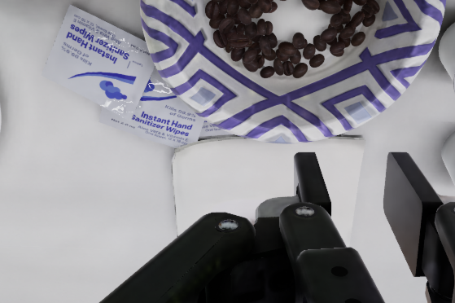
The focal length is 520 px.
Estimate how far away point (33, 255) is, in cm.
36.8
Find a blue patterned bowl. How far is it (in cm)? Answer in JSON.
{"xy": [306, 90], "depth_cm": 30.6}
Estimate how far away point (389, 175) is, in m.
0.165
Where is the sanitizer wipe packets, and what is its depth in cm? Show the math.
Position in the image: (111, 77)
Opposite edges: (55, 39), (146, 85)
Span in the image = √((146 - 55)² + (85 - 39)²) = 102 px
Real span ≈ 5.5 cm
Depth = focal length · real span / span in the image = 520 · 5.5 / 102 = 28.0 cm
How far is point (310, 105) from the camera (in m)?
0.299
